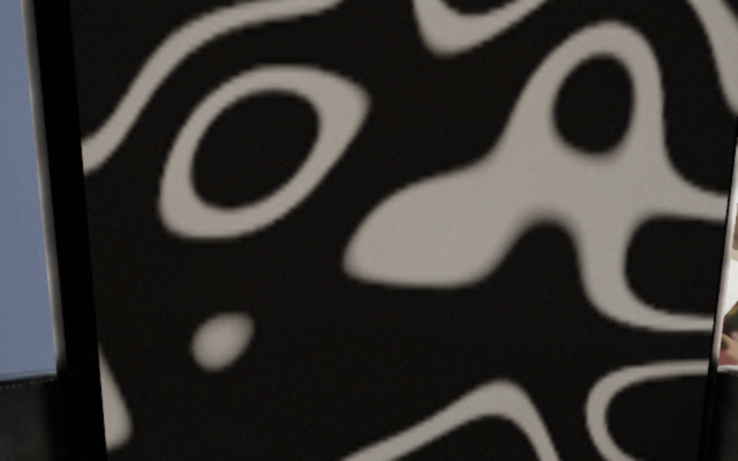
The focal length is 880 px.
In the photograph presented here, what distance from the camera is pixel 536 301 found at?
92mm

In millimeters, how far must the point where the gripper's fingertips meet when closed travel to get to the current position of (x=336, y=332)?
22

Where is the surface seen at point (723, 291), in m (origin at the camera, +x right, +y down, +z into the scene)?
(0.038, 0.007, 0.094)

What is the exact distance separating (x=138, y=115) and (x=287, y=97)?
0.047 feet

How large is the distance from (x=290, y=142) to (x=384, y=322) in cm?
2.1

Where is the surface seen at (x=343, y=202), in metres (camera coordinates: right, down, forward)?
(-0.003, -0.003, 0.088)

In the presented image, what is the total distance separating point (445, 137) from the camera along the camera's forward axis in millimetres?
87

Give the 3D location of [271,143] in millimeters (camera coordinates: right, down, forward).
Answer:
(-10, -9, 86)

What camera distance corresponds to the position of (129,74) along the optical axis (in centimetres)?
8.3

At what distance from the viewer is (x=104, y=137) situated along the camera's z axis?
85mm

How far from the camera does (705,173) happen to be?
0.09 meters

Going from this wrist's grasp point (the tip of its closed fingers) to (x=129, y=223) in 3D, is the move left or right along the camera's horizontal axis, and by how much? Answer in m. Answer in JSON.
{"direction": "left", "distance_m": 0.026}

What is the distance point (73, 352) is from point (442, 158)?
0.140 feet

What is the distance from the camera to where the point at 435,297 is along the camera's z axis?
9.1 centimetres

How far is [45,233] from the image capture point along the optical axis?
8.8 centimetres

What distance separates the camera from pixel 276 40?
0.274ft

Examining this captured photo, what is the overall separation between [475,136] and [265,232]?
2.3cm

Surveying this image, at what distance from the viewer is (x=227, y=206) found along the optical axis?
0.287 ft

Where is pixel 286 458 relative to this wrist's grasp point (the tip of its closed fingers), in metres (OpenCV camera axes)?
(-0.012, 0.001, -0.014)
